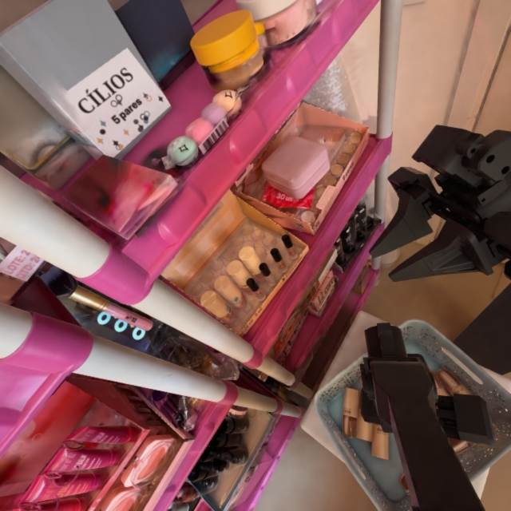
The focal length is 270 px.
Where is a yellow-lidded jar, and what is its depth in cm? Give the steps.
Location: (232, 55)
Edges: (201, 66), (256, 38)
Size in pixels = sqrt((256 - 201)^2 + (66 - 38)^2) = 62 px
True size ≈ 6.0 cm
Distance = focal length * true size / size in pixels = 270 * 6.0 / 62 = 26.1 cm
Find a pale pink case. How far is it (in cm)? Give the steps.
Location: (299, 154)
Edges: (278, 147), (316, 183)
Size in pixels = sqrt((316 - 278)^2 + (183 - 147)^2) = 52 px
True size ≈ 10.6 cm
Distance = focal length * true size / size in pixels = 270 * 10.6 / 52 = 55.0 cm
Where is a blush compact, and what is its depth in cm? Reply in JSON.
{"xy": [146, 465], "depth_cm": 36.1}
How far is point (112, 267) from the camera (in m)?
0.191
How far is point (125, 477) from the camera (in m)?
0.351
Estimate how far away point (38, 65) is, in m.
0.205
